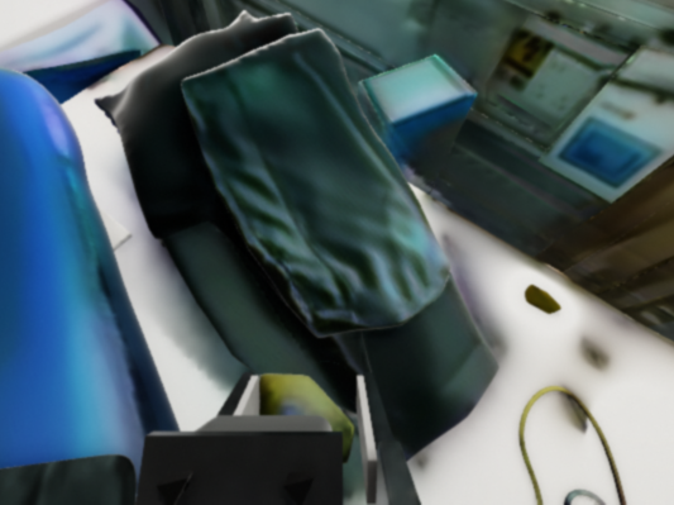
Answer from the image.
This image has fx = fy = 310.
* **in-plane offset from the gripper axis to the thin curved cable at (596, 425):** right by 0.281 m; down by 0.137 m
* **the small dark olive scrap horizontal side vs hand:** right
